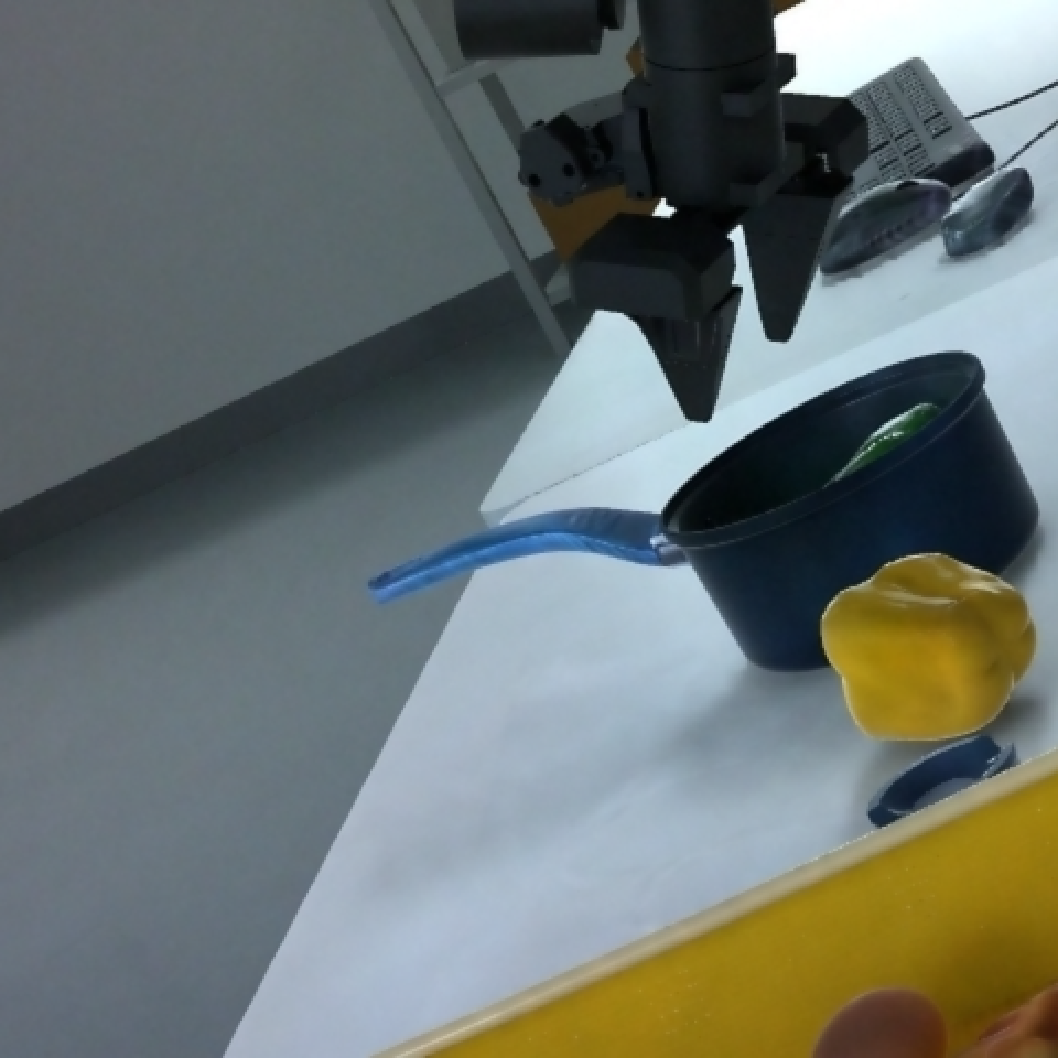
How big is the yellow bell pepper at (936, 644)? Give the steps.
Physical size ≈ 9.0 cm
Endpoints: (842, 683), (1027, 608)
Apparent size = sqrt((1027 - 842)^2 + (683 - 608)^2) = 200 px
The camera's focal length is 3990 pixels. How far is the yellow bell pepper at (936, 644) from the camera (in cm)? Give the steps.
Distance = focal length * physical size / apparent size = 3990 * 9.0 / 200 = 179.6 cm
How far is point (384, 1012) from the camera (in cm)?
174.2
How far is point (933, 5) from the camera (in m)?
3.428
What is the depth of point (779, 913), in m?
1.432
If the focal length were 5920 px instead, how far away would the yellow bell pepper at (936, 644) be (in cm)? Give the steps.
Distance = focal length * physical size / apparent size = 5920 * 9.0 / 200 = 266.4 cm
